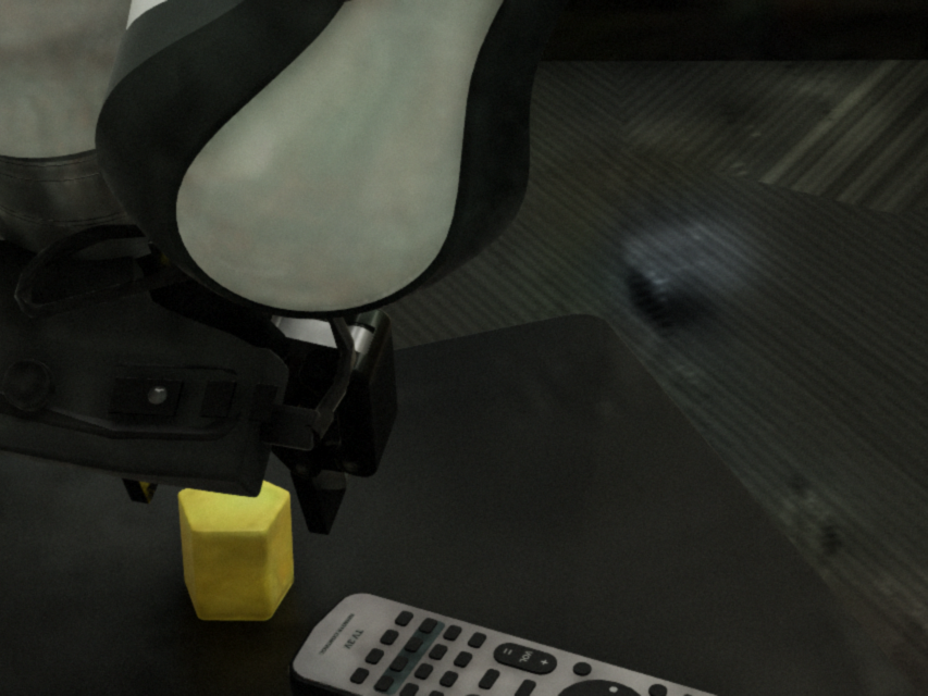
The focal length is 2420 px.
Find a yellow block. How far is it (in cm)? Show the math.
Location: (235, 536)
Endpoints: (183, 557), (292, 548)
Apparent size = √((292 − 183)² + (557 − 548)²) = 109 px
Real size ≈ 3.9 cm
Depth = focal length × real size / apparent size = 2420 × 3.9 / 109 = 86.6 cm
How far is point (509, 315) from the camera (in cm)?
268.3
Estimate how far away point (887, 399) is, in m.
2.521
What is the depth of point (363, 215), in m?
0.545
